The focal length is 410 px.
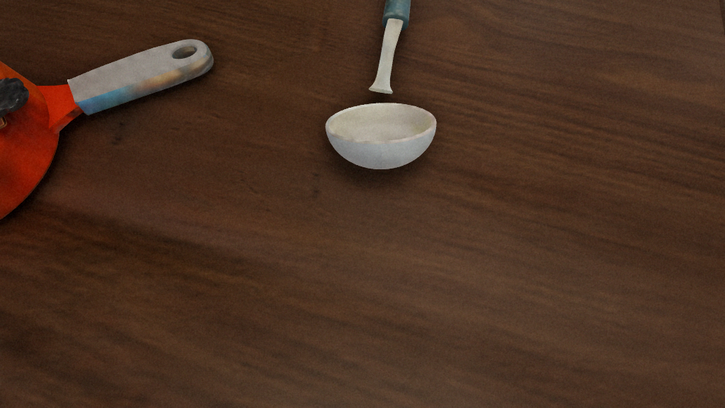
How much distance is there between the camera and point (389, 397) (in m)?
0.148

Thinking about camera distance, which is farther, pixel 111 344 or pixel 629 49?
pixel 629 49

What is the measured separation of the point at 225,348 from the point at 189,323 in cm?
1.8

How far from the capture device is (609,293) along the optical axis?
16.7 centimetres

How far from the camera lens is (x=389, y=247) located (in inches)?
6.83

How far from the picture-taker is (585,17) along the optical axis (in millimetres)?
237

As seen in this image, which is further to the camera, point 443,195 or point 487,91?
point 487,91

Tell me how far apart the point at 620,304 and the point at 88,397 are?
20.3 centimetres

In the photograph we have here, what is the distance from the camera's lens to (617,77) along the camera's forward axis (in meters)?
0.218

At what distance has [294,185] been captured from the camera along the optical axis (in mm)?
185

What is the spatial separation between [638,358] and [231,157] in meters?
0.186

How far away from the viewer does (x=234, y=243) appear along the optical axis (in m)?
0.173

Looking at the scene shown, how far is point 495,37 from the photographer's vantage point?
228mm

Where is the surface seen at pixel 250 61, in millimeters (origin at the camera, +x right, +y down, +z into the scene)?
(-59, -75, 216)

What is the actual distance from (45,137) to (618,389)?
0.253 m

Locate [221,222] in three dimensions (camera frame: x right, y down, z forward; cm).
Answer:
(-6.0, 0.8, 17.7)

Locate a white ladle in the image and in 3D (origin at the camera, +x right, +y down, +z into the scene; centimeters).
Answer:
(372, 134), at (0.5, -3.3, 19.6)
